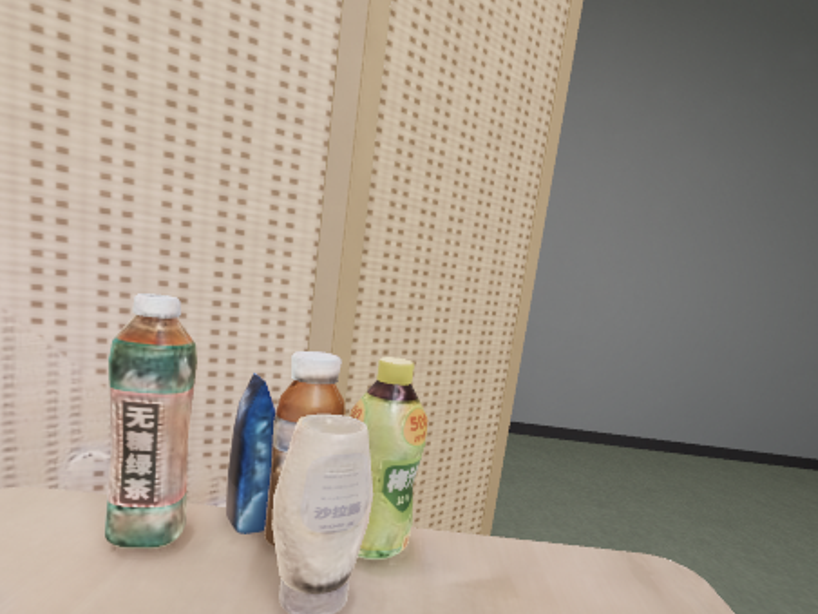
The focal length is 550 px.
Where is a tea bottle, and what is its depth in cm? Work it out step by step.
Position in the image: (163, 354)
Opposite edges: (148, 548), (153, 317)
Apparent span = √((153 - 148)² + (548 - 317)²) = 231 px
Actual span ≈ 18.8 cm
Distance = focal length × actual span / apparent span = 550 × 18.8 / 231 = 44.8 cm
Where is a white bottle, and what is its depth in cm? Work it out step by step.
Position in the image: (332, 464)
Opposite edges: (317, 593), (328, 414)
Apparent span = √((328 - 317)² + (593 - 414)²) = 179 px
Actual span ≈ 12.8 cm
Distance = focal length × actual span / apparent span = 550 × 12.8 / 179 = 39.3 cm
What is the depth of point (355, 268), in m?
0.809
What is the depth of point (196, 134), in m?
0.665
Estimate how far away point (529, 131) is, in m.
1.005
